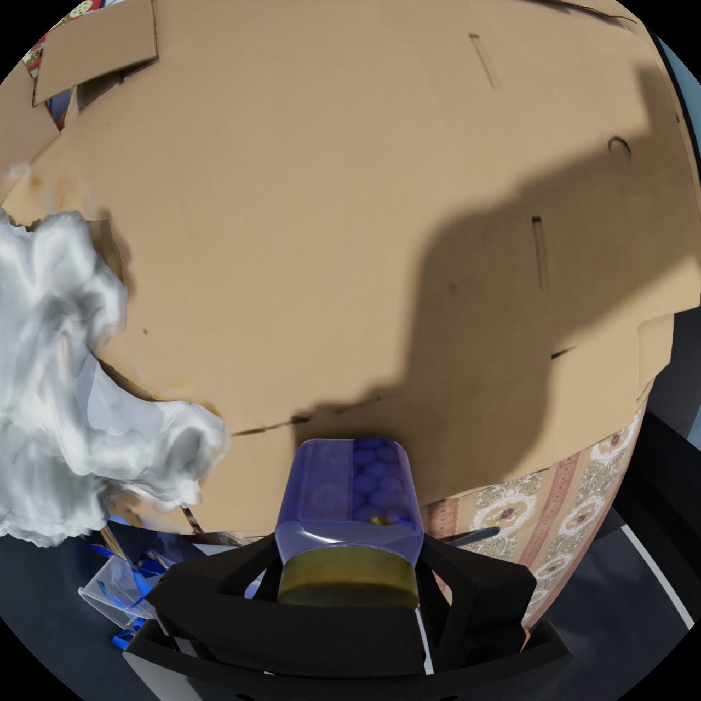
The blue filled jar at (325,460) sits fourteen centimetres from the camera.
The distance from the camera to the point at (325,115) comes out to eleven centimetres.
For the point at (610,535) versus the point at (649,237), the deeper object is the point at (610,535).
